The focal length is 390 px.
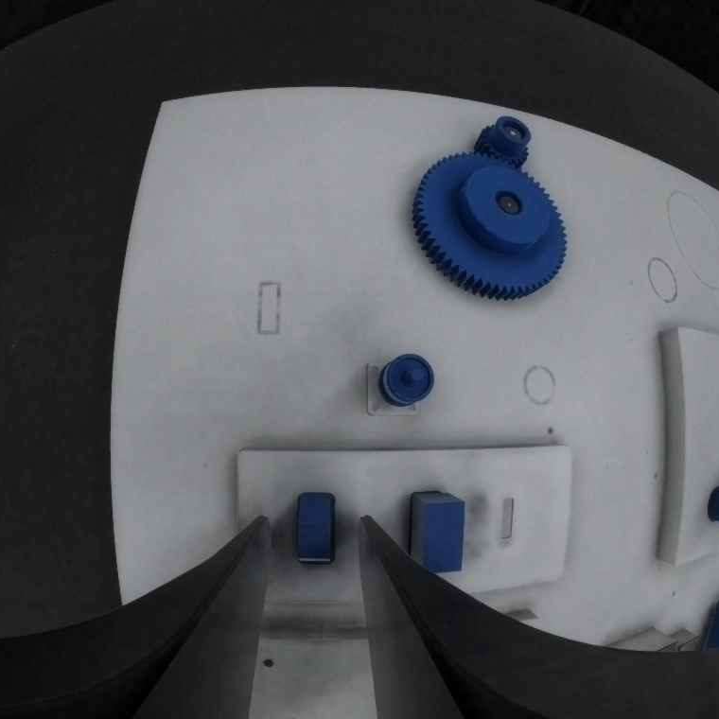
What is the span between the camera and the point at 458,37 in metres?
0.180

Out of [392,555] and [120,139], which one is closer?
[392,555]

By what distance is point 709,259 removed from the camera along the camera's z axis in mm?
164

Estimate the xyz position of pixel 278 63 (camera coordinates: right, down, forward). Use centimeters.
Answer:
(-3.7, -15.6, 16.3)

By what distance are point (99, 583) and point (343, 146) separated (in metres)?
0.205

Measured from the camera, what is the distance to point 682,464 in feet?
0.416

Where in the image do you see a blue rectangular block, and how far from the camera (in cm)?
(433,539), 10.1 cm

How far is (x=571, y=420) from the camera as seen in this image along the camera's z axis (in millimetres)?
137

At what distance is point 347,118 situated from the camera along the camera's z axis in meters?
0.151

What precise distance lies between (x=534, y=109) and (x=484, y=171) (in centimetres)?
9.8

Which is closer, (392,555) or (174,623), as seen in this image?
(174,623)

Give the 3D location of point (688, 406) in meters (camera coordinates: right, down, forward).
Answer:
(0.144, 0.015, 0.130)

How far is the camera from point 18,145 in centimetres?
14.4

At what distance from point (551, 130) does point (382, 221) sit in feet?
0.374

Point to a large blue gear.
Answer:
(533, 236)

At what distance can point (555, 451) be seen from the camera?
125 millimetres

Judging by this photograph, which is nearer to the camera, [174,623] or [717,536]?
[174,623]

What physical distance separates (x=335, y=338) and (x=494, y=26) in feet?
0.802

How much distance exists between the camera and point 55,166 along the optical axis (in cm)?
14.3

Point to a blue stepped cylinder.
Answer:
(394, 379)
